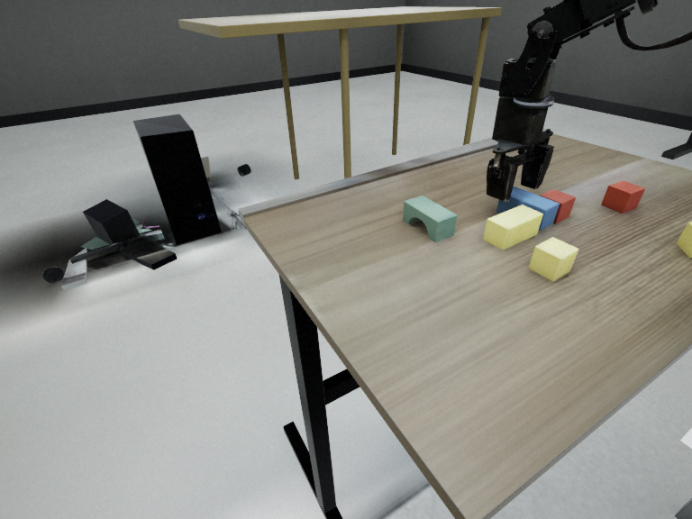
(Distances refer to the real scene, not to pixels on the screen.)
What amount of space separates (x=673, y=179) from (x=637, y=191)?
15.4cm

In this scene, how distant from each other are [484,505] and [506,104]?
38.7 cm

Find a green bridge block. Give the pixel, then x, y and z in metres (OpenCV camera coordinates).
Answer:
(435, 221), at (0.099, -0.042, 0.414)

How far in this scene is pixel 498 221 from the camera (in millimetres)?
408

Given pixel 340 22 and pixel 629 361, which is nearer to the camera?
pixel 629 361

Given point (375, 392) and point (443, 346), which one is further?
point (443, 346)

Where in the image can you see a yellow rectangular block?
(524, 223)

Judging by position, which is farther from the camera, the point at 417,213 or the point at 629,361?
the point at 417,213

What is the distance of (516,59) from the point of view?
391 millimetres

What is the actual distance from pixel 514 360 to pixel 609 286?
14.9 centimetres

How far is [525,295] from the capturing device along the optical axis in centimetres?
35.0

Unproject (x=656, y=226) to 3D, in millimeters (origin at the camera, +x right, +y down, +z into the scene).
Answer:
(367, -39, 441)

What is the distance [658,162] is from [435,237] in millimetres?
454

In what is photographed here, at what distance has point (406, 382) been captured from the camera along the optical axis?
0.276 metres

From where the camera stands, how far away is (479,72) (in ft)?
6.119

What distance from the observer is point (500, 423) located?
0.813 ft

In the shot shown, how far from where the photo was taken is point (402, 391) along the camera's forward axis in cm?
27.0

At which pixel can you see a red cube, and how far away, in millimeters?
(565, 210), 449 millimeters

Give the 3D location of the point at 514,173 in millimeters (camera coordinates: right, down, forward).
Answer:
(189, -97, 421)

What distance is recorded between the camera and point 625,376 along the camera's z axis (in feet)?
0.900

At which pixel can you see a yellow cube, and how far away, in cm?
[547, 265], 36.2 cm
